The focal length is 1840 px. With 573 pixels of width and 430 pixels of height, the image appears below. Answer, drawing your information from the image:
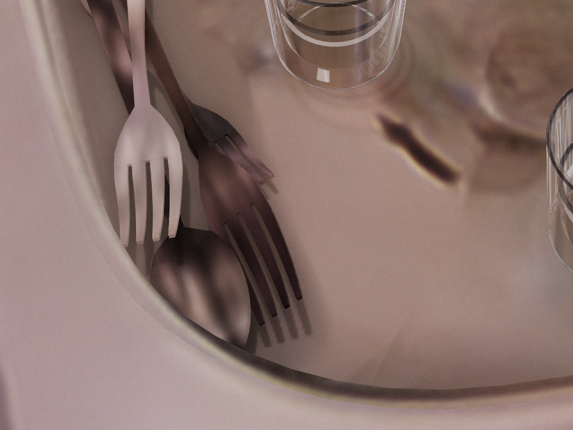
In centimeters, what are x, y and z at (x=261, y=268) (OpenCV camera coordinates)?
(-0.9, 1.9, 64.7)

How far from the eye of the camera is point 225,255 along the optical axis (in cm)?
64.9

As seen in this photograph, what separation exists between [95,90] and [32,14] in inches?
2.82

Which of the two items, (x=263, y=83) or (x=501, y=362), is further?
(x=263, y=83)

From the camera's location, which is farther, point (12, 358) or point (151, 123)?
point (151, 123)

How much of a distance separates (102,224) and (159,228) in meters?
0.06

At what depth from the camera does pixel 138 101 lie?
67.9cm

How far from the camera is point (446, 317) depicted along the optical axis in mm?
643

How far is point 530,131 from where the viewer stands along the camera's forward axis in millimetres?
683

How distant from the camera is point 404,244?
0.66 m

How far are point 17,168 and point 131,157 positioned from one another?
0.255 feet

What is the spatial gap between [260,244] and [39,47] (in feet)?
0.34

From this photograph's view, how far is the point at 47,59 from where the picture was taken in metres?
0.62

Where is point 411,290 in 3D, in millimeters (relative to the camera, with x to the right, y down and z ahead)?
(44, 27, 651)

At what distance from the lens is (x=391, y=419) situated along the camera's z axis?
0.55 meters

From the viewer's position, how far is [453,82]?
0.69 m

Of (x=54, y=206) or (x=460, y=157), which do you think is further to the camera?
(x=460, y=157)
